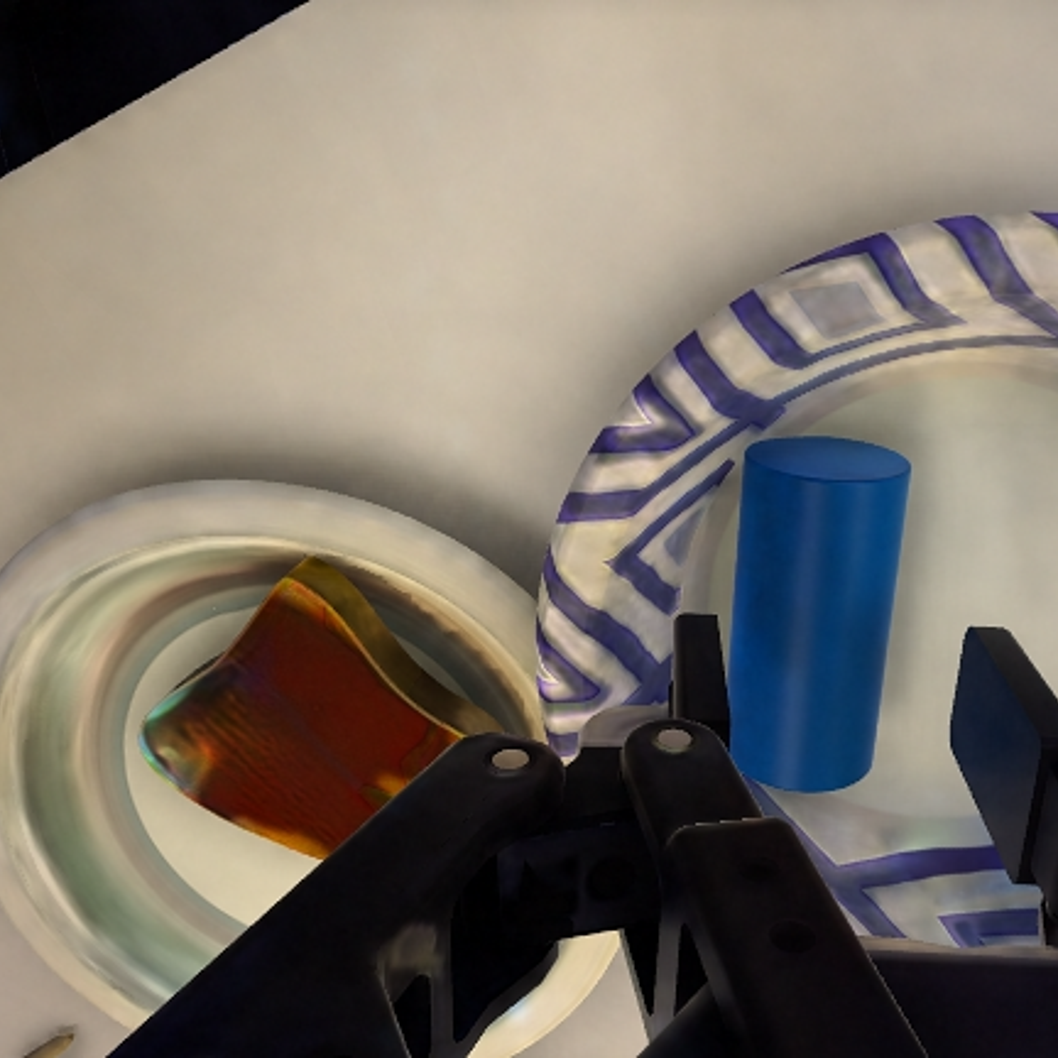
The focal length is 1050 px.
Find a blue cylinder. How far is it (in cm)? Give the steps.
Pixel: (824, 554)
Opposite edges: (784, 790), (831, 436)
Size in pixels = sqrt((831 - 784)**2 + (790 - 436)**2) = 357 px
Real size ~ 6.5 cm
Distance from the camera = focal length * real size / size in pixels = 1050 * 6.5 / 357 = 19.1 cm
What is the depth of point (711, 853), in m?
0.095
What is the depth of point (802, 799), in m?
0.220
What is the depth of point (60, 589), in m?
0.210
